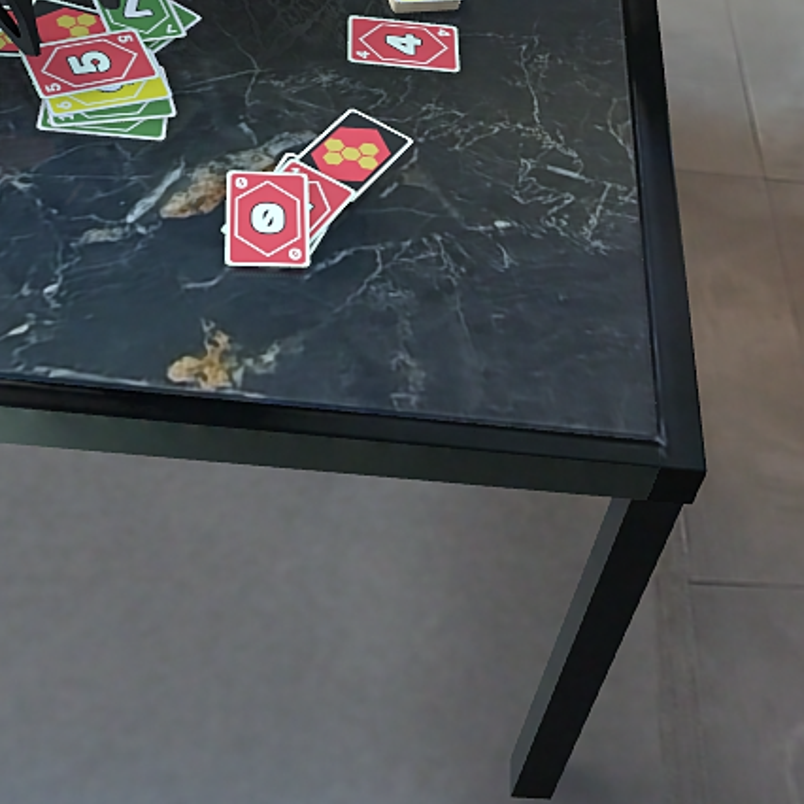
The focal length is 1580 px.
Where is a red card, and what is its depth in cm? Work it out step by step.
Pixel: (372, 48)
Edges: (347, 38), (458, 49)
Apparent size = sqrt((458 - 347)^2 + (49 - 38)^2) = 112 px
Real size: about 8.7 cm
Depth = focal length * real size / apparent size = 1580 * 8.7 / 112 = 122.7 cm
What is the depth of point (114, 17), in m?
1.188
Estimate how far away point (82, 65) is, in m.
1.144
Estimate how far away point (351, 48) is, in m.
1.228
